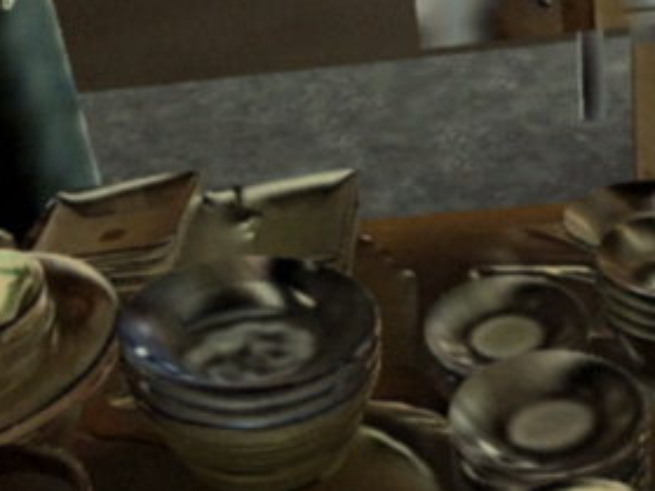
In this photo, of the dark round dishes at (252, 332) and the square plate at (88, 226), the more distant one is the square plate.
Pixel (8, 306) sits 69.8 centimeters from the camera.
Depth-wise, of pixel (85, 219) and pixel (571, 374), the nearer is pixel (571, 374).
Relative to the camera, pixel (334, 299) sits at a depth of 67.7 centimeters.
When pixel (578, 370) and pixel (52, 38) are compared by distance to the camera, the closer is pixel (578, 370).
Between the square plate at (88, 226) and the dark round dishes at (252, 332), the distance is 22.8 centimeters.
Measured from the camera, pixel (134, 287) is 80.4 centimeters away.
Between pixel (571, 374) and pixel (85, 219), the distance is 38.5 centimeters.
